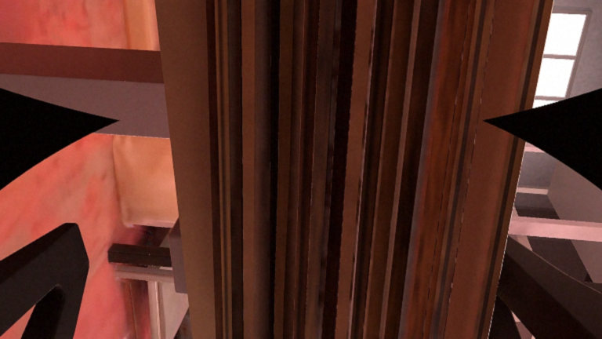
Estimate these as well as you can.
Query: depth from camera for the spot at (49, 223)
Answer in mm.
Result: 1467
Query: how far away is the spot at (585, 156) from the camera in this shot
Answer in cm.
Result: 1.6
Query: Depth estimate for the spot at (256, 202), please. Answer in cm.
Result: 13.5
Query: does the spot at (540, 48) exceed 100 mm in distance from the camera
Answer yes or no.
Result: no
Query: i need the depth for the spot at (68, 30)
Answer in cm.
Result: 148.9
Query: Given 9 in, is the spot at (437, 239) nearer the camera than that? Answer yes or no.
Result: yes
